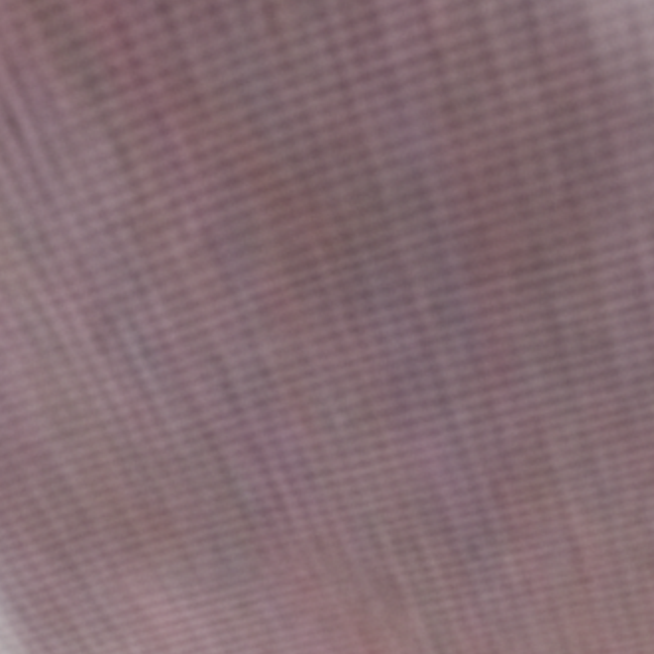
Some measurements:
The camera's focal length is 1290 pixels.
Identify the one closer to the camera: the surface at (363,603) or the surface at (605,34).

The surface at (605,34)

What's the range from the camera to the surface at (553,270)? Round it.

21cm

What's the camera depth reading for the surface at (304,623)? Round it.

25cm

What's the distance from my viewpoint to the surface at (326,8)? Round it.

19cm

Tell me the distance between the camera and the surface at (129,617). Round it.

25cm

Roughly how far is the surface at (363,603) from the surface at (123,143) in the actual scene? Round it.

10cm

